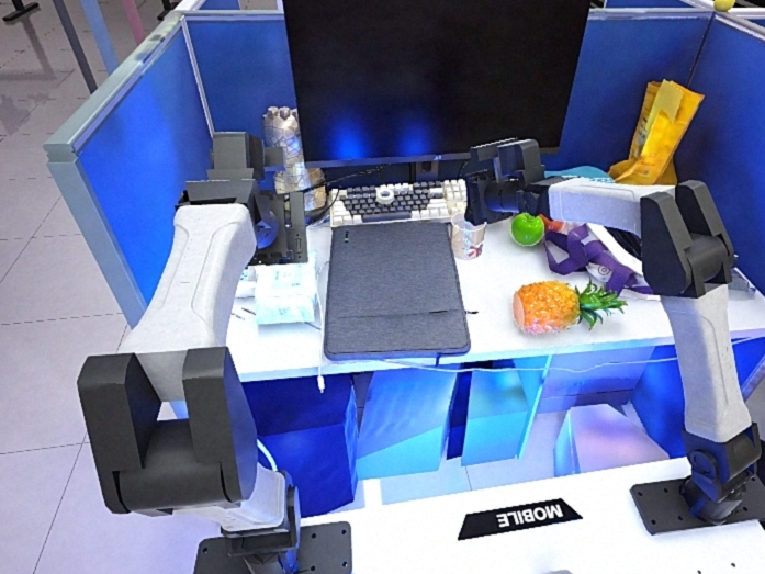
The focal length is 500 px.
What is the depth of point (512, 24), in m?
1.012
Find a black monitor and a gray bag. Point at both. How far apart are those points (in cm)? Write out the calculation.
Black monitor: pixel (414, 79), depth ≈ 104.8 cm
Gray bag: pixel (413, 283), depth ≈ 106.4 cm
Offset in the image plane ≈ 42.9 cm
Depth offset = 106.4 − 104.8 = 1.6 cm
Distance = √(offset in the image plane² + depth offset²) = √(42.9² + 1.6²) = 42.9 cm
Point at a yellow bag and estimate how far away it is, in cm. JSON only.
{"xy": [652, 153], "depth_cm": 122.4}
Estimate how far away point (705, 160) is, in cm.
124.7
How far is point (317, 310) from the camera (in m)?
1.025
